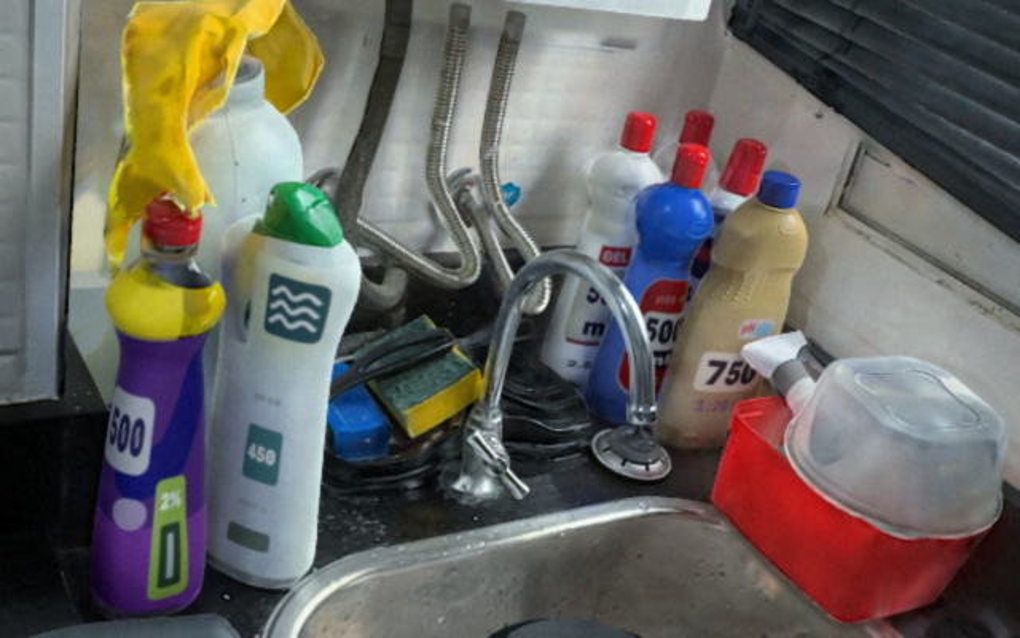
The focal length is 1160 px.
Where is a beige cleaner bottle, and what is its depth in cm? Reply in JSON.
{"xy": [708, 383], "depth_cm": 97.8}
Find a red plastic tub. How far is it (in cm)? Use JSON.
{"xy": [890, 573], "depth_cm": 79.8}
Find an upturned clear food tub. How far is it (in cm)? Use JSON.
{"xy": [867, 464], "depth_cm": 78.8}
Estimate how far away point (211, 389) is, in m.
0.746
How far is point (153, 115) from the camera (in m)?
0.611
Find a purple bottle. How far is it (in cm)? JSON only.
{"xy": [129, 567], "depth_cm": 67.1}
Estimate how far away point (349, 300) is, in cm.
66.1
